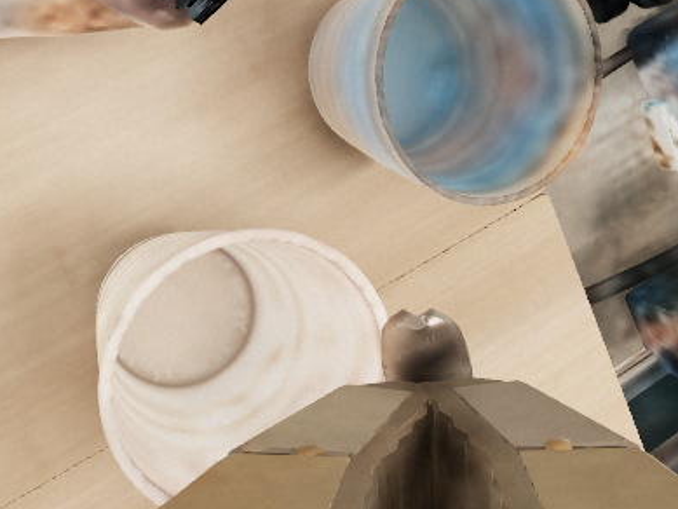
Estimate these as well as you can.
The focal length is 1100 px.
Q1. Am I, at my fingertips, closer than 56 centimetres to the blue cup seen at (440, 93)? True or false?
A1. True

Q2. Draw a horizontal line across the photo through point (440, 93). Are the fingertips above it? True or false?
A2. False

